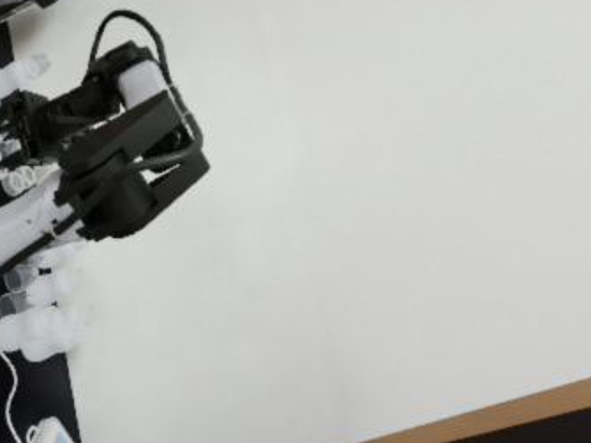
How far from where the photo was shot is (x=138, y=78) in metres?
0.701

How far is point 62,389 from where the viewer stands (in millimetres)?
1028

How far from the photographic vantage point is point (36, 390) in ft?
3.148

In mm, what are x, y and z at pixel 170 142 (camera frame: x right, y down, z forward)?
(-130, -82, 605)

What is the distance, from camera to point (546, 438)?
895mm

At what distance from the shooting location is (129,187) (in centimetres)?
55.5

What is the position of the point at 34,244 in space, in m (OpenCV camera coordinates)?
(-0.246, 0.021, 0.547)

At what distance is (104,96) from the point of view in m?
0.750

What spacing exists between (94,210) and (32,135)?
28.6 cm

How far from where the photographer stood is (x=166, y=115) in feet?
1.842

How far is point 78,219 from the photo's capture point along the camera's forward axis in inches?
21.22
